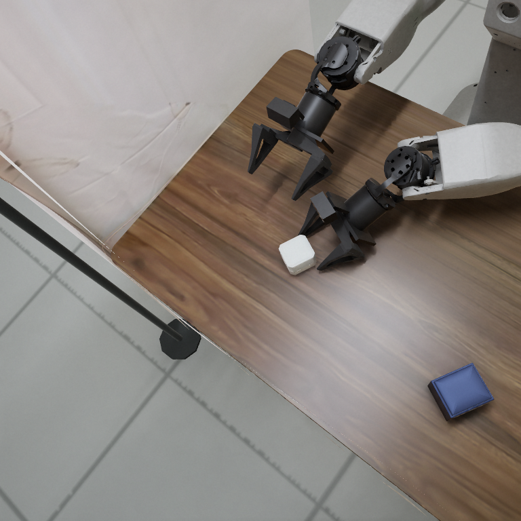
The estimated width of the dark blue ring box at (463, 387) is 7.6 cm.
The 3D distance between the dark blue ring box at (463, 387) and the white ring box at (295, 262) comes to 32.2 cm.
The white ring box at (295, 262) has a width of 5.3 cm.
The camera is separated from the white ring box at (295, 262) by 86.6 cm.
